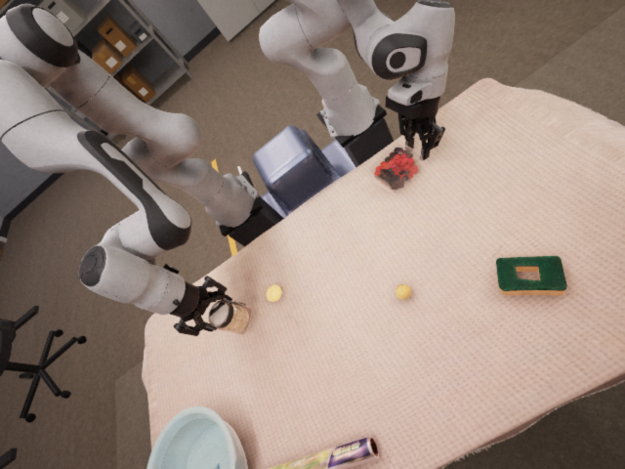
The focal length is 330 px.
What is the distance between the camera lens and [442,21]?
0.63 meters

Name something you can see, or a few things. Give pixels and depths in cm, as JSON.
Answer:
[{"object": "glass jar", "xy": [239, 319], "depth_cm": 83.5}, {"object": "clear box", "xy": [395, 189], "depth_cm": 86.6}]

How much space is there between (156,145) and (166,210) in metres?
0.30

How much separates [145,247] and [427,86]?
66.9 cm

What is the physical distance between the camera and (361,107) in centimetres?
99.4

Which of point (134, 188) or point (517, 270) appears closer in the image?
point (134, 188)

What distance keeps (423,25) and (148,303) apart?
754mm

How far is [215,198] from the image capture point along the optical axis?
3.344ft

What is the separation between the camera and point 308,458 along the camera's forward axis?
66.5 cm

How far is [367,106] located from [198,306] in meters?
0.75

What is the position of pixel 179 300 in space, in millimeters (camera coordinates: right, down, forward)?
(-272, 135, 673)

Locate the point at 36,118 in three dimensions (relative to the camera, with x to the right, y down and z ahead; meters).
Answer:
(-0.458, -0.192, 0.547)

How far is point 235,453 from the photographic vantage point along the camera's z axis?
2.340 feet

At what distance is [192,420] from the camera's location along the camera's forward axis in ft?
2.60

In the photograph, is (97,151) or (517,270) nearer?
(97,151)

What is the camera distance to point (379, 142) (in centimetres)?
109.5

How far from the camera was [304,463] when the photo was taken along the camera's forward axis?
0.66m

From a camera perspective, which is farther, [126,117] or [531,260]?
[126,117]
